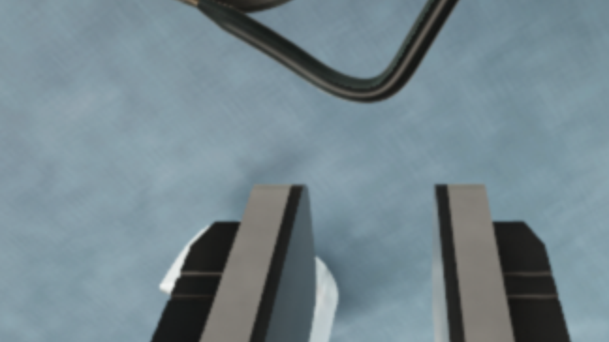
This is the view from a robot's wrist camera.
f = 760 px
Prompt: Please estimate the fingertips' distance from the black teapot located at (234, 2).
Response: 15.9cm away.

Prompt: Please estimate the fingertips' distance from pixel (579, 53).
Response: 24.0cm away.

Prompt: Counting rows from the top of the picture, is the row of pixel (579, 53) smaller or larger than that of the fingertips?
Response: The row number is smaller for pixel (579, 53).

